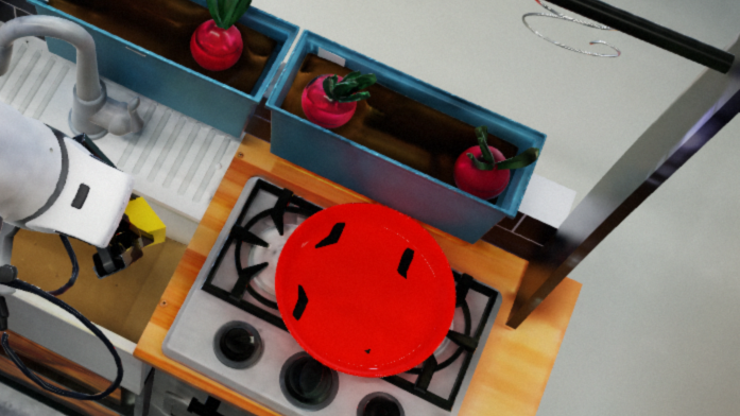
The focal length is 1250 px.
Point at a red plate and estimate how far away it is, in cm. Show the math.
Location: (356, 307)
Edge pixels: (274, 290), (455, 290)
Span in pixels = 455 − 274 = 181 px
Actual span ≈ 18.3 cm
Distance from the camera = focal length × actual span ÷ span in pixels = 1250 × 18.3 ÷ 181 = 126.4 cm
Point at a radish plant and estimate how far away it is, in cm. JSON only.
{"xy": [217, 33], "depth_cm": 125.2}
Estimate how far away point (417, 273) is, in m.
1.289
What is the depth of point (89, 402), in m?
1.672
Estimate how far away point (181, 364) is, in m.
1.266
